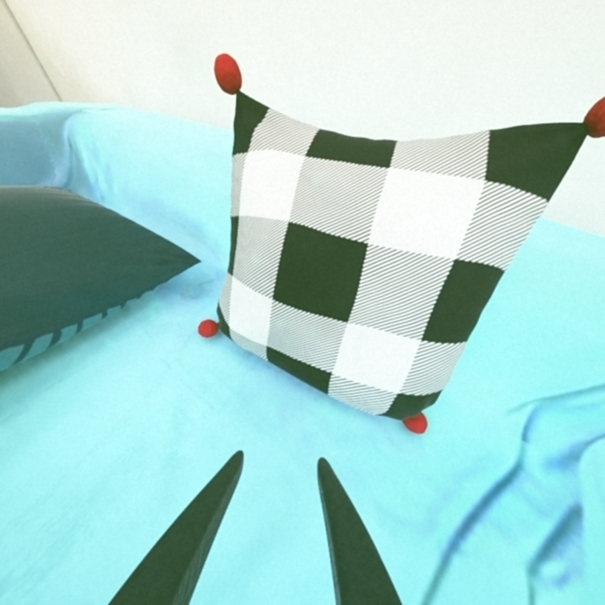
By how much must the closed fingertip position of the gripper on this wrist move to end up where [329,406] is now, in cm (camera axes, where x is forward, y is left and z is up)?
(16.5, -5.4, -6.1)

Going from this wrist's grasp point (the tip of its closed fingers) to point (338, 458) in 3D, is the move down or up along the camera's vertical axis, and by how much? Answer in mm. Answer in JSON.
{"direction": "down", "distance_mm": 106}

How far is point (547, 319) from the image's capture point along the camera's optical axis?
24.5 centimetres

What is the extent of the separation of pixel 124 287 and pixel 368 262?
361mm

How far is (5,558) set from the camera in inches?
6.45

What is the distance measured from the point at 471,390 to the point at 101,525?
0.499m

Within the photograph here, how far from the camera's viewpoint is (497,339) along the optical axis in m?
0.274

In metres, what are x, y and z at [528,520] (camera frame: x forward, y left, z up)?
(0.218, -0.267, -0.257)

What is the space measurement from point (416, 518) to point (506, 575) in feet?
0.292

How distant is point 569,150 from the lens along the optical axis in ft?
0.519

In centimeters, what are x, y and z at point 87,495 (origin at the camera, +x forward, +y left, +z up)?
(19.3, 22.4, -20.2)

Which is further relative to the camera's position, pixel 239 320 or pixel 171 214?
pixel 171 214

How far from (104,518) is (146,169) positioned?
640 mm

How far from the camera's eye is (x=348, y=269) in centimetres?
18.4

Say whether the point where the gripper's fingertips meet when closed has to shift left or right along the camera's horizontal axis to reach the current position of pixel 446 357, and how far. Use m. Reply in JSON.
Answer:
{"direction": "right", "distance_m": 0.165}

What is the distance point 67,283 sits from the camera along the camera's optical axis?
242 millimetres

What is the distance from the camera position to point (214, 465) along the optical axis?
0.718ft

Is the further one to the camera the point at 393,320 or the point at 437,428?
the point at 437,428

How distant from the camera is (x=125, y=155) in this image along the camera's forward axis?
473 millimetres

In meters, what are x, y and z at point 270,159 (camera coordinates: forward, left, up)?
(0.214, 0.037, 0.166)

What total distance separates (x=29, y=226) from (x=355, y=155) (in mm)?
435

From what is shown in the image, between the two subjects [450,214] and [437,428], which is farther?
[437,428]

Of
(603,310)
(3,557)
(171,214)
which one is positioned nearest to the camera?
(3,557)

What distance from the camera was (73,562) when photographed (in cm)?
16.6

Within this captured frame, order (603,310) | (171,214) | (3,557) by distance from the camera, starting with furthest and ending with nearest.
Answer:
(171,214)
(603,310)
(3,557)

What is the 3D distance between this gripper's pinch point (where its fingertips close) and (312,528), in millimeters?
168

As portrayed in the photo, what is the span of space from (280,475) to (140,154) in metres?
0.721
